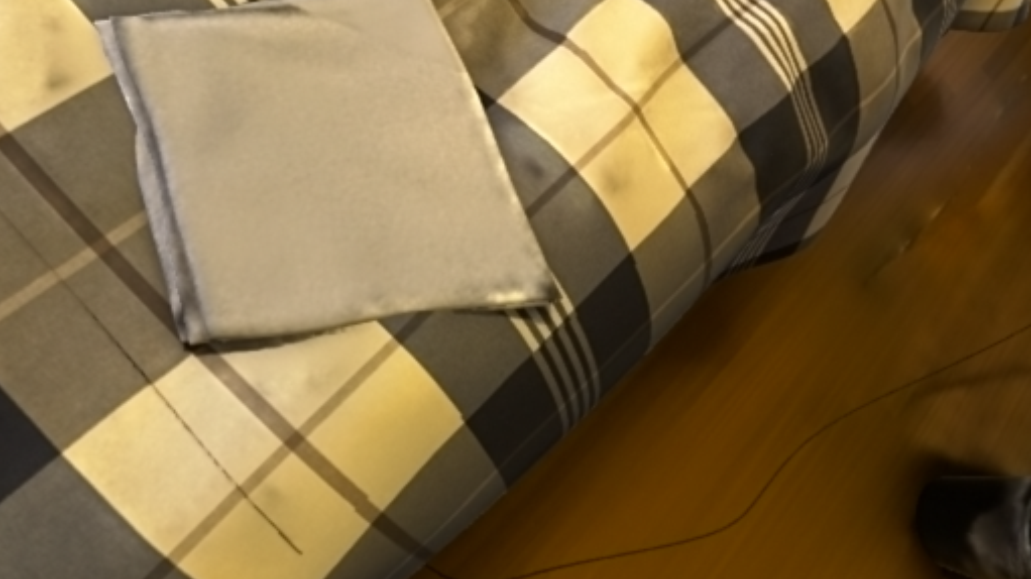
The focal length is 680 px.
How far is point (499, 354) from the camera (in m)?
0.423
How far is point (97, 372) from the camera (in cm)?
34.9
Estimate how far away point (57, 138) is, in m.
0.371
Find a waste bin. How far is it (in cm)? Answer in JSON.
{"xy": [1015, 529], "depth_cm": 113.9}
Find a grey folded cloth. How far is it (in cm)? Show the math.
Position in the image: (372, 168)
Opposite edges: (141, 190), (494, 135)
Size in the image = sqrt((494 - 141)**2 + (190 - 135)**2) = 357 px
Physical size ~ 20.3 cm
Depth = focal length * physical size / size in the image = 680 * 20.3 / 357 = 38.7 cm
